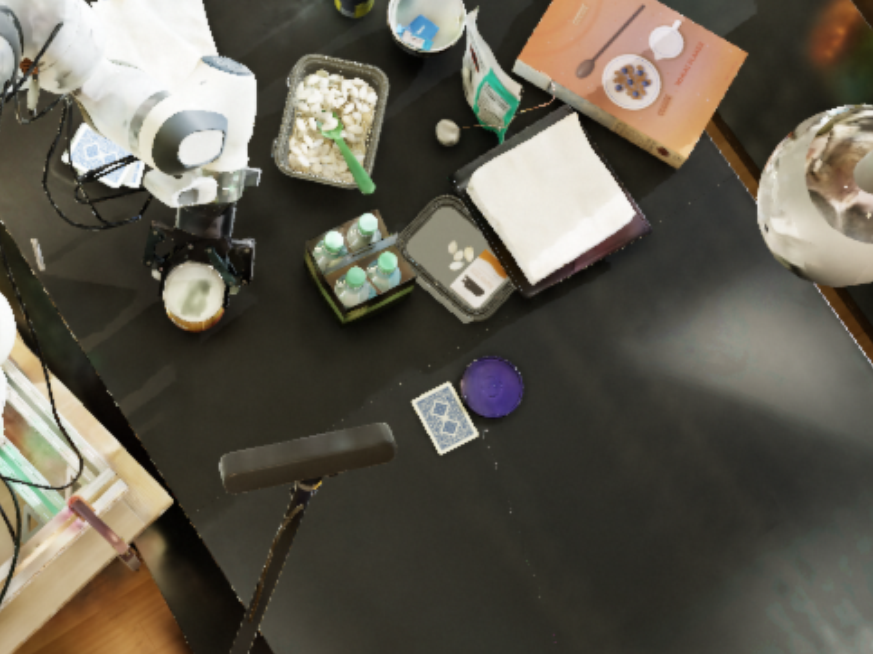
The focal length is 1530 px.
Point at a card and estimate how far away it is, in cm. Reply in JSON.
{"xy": [436, 416], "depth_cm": 217.1}
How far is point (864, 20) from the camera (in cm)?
263.8
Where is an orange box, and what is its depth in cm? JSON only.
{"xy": [599, 71], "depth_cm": 223.5}
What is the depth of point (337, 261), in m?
2.035
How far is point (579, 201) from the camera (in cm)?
214.8
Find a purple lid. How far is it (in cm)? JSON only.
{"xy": [488, 396], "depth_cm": 217.8}
